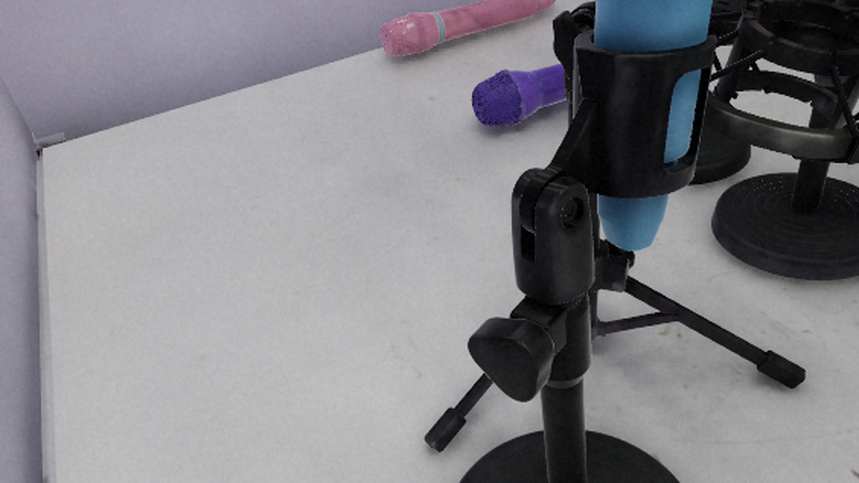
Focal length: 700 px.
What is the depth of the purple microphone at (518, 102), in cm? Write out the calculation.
Physical size ~ 4.6 cm
Endpoints: (515, 70), (520, 121)
Size in the image = sqrt((520 - 515)**2 + (121 - 70)**2) = 51 px
Distance = focal length * physical size / size in the image = 700 * 4.6 / 51 = 63.1 cm
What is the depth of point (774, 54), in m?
0.24
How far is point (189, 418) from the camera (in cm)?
41.2
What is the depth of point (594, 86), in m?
0.20
